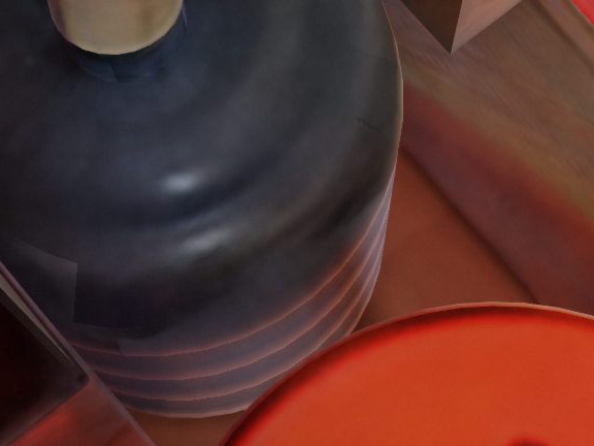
Q: Can you tell how much farther the camera is from point (430,230) than from point (538,106)?
a. 222.4 cm
b. 59.3 cm
c. 114.8 cm
d. 30.6 cm
A: d.
Q: How far off is point (101,338) from whoever took this picture?
a. 8.1 cm
b. 17.6 cm
c. 83.7 cm
d. 38.4 cm
A: c.
Q: Point (521,117) — depth?
a. 12.9 cm
b. 24.6 cm
c. 47.1 cm
d. 90.0 cm
A: d.
Q: Guess how far point (241,70) is from the lens.
a. 78.8 cm
b. 138.8 cm
c. 44.8 cm
d. 244.4 cm
A: a.
Q: what's the real distance point (101,338) to point (433,323)
a. 55.7 cm
b. 19.2 cm
c. 32.7 cm
d. 11.2 cm
A: b.
Q: Is point (384,91) farther from the camera than point (433,323), or is it the other way around?
a. point (433,323)
b. point (384,91)
A: b.
